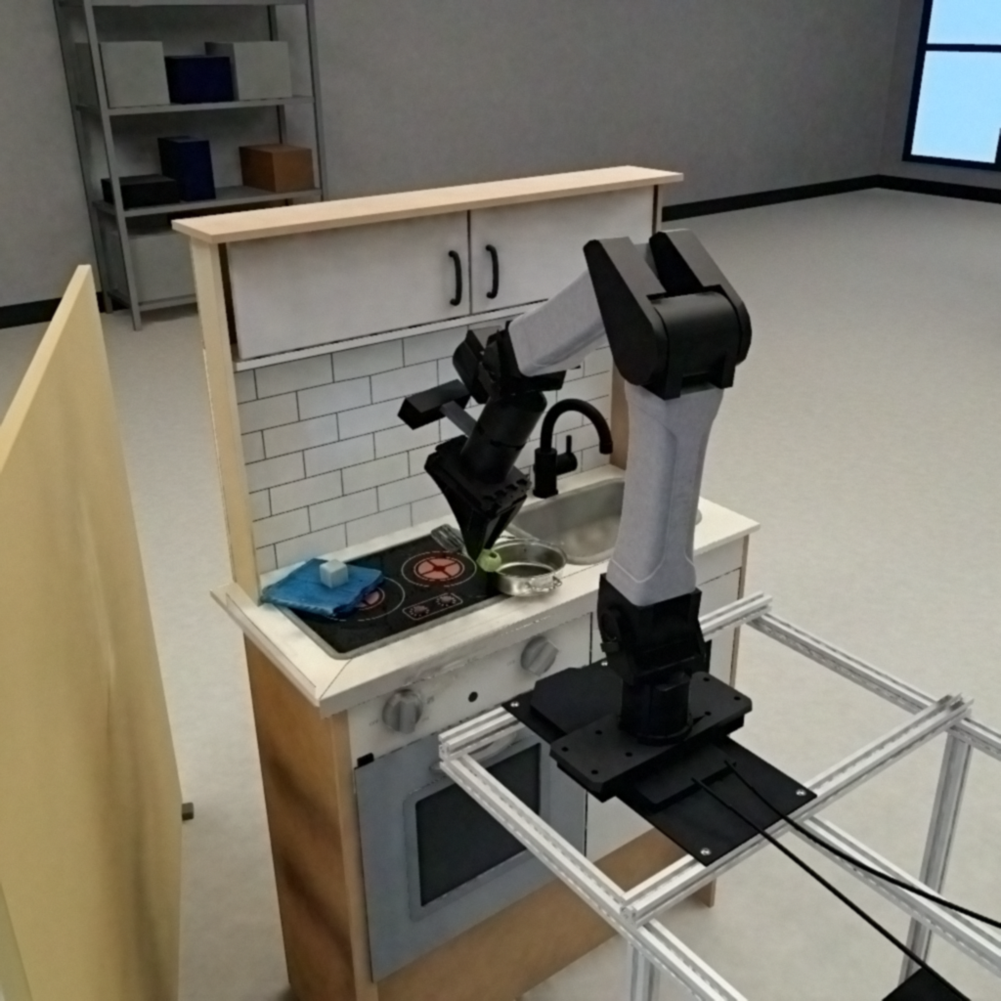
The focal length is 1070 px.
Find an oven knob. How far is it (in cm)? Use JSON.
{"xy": [542, 660], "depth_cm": 123.6}
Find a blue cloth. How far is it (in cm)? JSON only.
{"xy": [302, 581], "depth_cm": 126.5}
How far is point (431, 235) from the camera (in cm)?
121.2
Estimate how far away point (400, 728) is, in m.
1.144
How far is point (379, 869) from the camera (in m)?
1.211
